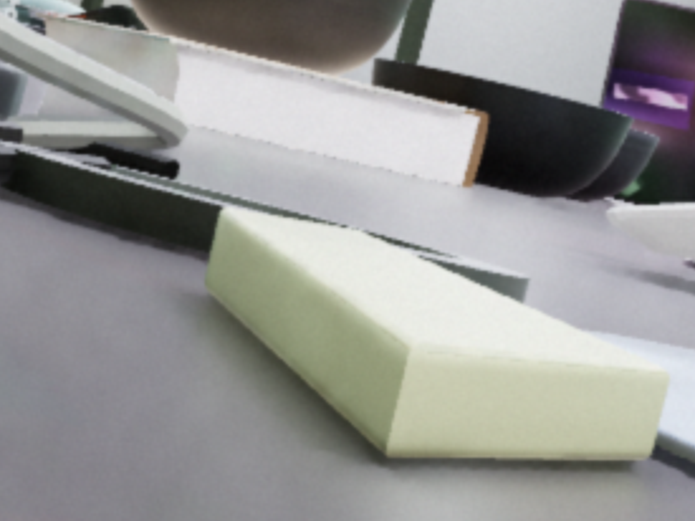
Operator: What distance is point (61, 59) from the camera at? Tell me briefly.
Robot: Roughly 28.0 cm.
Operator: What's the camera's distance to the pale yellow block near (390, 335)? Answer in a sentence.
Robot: The depth is 12.1 cm.
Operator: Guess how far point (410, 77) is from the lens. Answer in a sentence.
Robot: I'd say 107.7 cm.
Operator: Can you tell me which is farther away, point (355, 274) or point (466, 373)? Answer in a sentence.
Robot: Point (355, 274) sits farther back.
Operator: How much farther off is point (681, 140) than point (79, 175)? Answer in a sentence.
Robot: Point (681, 140) sits 149.9 cm further back.
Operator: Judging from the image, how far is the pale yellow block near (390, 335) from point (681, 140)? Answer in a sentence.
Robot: I get 164.6 cm.
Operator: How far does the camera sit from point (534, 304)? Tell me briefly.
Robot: Approximately 28.2 cm.
